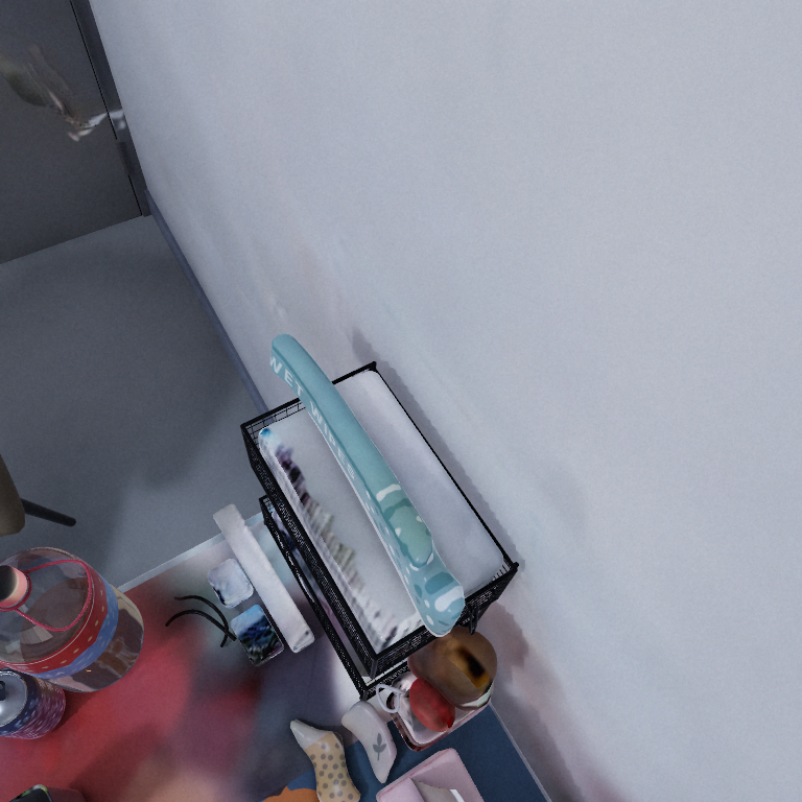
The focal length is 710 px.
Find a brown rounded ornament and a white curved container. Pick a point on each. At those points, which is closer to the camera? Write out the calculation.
Brown rounded ornament: pixel (443, 676), depth: about 66.6 cm
White curved container: pixel (370, 734), depth: about 81.3 cm
Comparison: 66.6 < 81.3
Answer: brown rounded ornament
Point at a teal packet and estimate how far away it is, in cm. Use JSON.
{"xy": [429, 583], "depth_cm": 56.6}
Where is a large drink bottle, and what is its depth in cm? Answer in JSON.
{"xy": [71, 632], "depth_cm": 63.9}
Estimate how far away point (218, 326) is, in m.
1.821
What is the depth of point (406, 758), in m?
0.821
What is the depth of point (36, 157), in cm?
176.0
